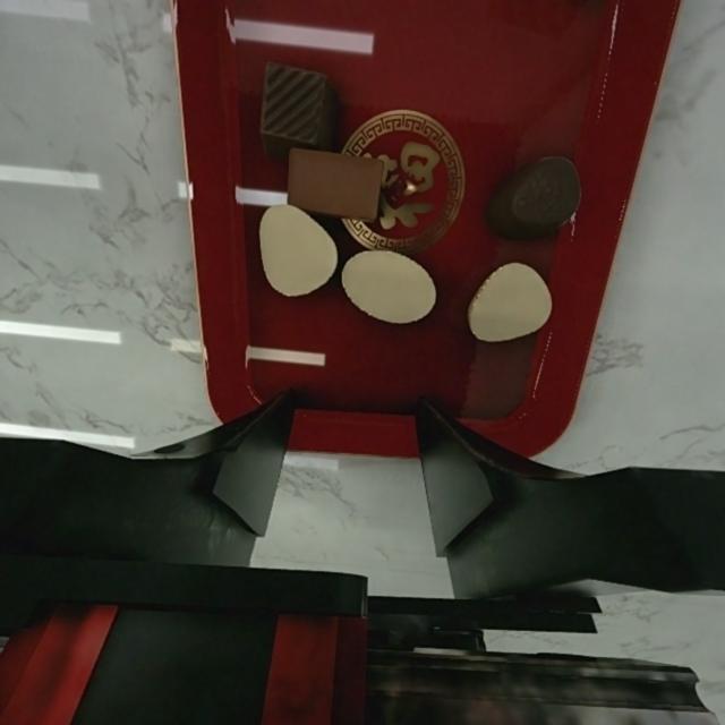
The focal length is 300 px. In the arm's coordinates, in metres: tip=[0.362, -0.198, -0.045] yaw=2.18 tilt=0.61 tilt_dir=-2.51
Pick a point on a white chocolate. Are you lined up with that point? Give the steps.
White chocolate: at (383, 281)
Where the gripper would land if lowered vertically: (356, 385)
Error right in the picture ≈ 0.009 m
Error up in the picture ≈ 0.052 m
Picture right, in the arm's axes = (cos(yaw), sin(yaw)) = (cos(2.18), sin(2.18)) = (-0.572, 0.820)
Picture up, in the arm's axes = (-sin(yaw), cos(yaw)) = (-0.820, -0.572)
Move = error right × picture right + error up × picture up = 0.009 × (-0.572, 0.820) + 0.052 × (-0.820, -0.572) = (-0.048, -0.022) m
Goal = tip + move = (0.362, -0.198) + (-0.048, -0.022) = (0.314, -0.220) m
Length of the move = √((-0.048)² + (-0.022)²) = 0.053 m
Lined up (within 0.02 m)? 0.053 ≥ 0.02, so no
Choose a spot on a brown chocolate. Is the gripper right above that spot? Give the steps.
Brown chocolate: at (360, 185)
Where the gripper would land if lowered vertically: (356, 385)
Error right in the picture ≈ -0.001 m
Error up in the picture ≈ 0.087 m
Picture right, in the arm's axes = (cos(yaw), sin(yaw)) = (cos(2.18), sin(2.18)) = (-0.572, 0.820)
Picture up, in the arm's axes = (-sin(yaw), cos(yaw)) = (-0.820, -0.572)
Move = error right × picture right + error up × picture up = -0.001 × (-0.572, 0.820) + 0.087 × (-0.820, -0.572) = (-0.071, -0.051) m
Goal = tip + move = (0.362, -0.198) + (-0.071, -0.051) = (0.291, -0.249) m
Length of the move = √((-0.071)² + (-0.051)²) = 0.087 m
Lined up (within 0.02 m)? 0.087 ≥ 0.02, so no
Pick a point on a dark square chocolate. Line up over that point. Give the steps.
Dark square chocolate: at (308, 96)
Where the gripper would land if lowered vertically: (356, 385)
Error right in the picture ≈ -0.022 m
Error up in the picture ≈ 0.115 m
Picture right, in the arm's axes = (cos(yaw), sin(yaw)) = (cos(2.18), sin(2.18)) = (-0.572, 0.820)
Picture up, in the arm's axes = (-sin(yaw), cos(yaw)) = (-0.820, -0.572)
Move = error right × picture right + error up × picture up = -0.022 × (-0.572, 0.820) + 0.115 × (-0.820, -0.572) = (-0.082, -0.084) m
Goal = tip + move = (0.362, -0.198) + (-0.082, -0.084) = (0.280, -0.282) m
Length of the move = √((-0.082)² + (-0.084)²) = 0.117 m
Already lined up (within 0.02 m)? 0.117 ≥ 0.02, so no
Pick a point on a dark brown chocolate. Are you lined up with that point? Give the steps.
Dark brown chocolate: at (512, 212)
Where the gripper would land if lowered vertically: (356, 385)
Error right in the picture ≈ 0.058 m
Error up in the picture ≈ 0.080 m
Picture right, in the arm's axes = (cos(yaw), sin(yaw)) = (cos(2.18), sin(2.18)) = (-0.572, 0.820)
Picture up, in the arm's axes = (-sin(yaw), cos(yaw)) = (-0.820, -0.572)
Move = error right × picture right + error up × picture up = 0.058 × (-0.572, 0.820) + 0.080 × (-0.820, -0.572) = (-0.099, 0.002) m
Goal = tip + move = (0.362, -0.198) + (-0.099, 0.002) = (0.263, -0.196) m
Length of the move = √((-0.099)² + 0.002²) = 0.099 m
Lined up (within 0.02 m)? 0.099 ≥ 0.02, so no
